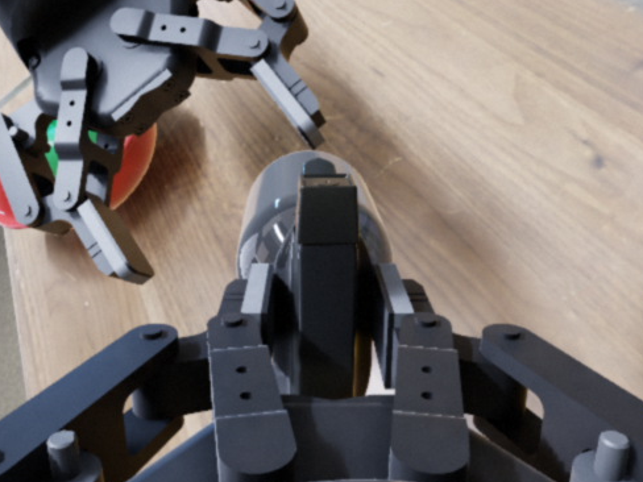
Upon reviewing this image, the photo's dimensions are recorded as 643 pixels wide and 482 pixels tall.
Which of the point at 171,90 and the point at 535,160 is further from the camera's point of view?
the point at 535,160

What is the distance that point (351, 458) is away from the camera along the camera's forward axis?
110 millimetres

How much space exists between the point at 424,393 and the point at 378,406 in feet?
0.035

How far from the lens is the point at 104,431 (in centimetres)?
12.7

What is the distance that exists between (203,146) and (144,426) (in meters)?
0.377

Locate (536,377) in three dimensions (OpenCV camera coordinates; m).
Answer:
(0.044, 0.028, 0.135)

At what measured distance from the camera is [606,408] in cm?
12.4

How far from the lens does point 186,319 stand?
417 mm

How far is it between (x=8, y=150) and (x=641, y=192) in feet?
0.967

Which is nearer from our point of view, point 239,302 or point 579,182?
point 239,302

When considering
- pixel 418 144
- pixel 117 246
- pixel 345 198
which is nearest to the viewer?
pixel 345 198

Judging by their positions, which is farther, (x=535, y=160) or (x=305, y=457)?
(x=535, y=160)

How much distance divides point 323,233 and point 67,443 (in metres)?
0.076

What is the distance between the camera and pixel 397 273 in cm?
18.7

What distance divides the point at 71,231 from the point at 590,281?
397 millimetres

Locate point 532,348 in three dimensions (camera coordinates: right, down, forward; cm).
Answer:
(4.7, 2.4, 14.5)

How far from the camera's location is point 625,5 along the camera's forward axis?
384 mm

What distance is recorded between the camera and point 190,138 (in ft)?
1.694

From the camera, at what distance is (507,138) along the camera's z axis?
0.373 meters

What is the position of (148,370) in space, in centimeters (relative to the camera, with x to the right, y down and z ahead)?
(-3.7, 2.8, 13.8)

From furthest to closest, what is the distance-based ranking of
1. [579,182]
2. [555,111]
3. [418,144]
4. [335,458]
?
[418,144] → [555,111] → [579,182] → [335,458]

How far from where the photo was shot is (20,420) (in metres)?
0.117

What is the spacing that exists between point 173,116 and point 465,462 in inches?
19.31
